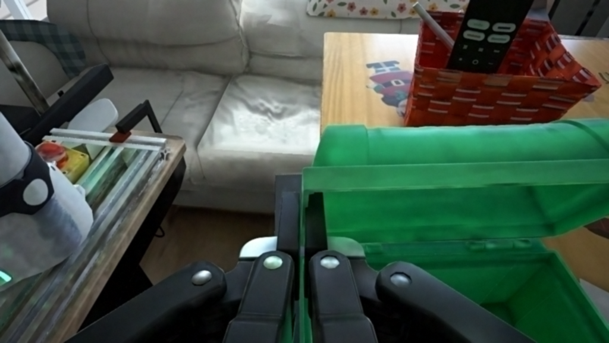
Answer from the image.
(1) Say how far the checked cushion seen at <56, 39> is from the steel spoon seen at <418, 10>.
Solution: 170.8 centimetres
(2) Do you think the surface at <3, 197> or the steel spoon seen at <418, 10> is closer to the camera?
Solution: The steel spoon seen at <418, 10>
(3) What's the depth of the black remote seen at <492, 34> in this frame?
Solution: 24.1 centimetres
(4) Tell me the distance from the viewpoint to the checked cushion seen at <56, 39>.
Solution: 147.2 centimetres
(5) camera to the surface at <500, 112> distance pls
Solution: 29.1 centimetres
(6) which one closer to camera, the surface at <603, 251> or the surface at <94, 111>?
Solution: The surface at <603, 251>
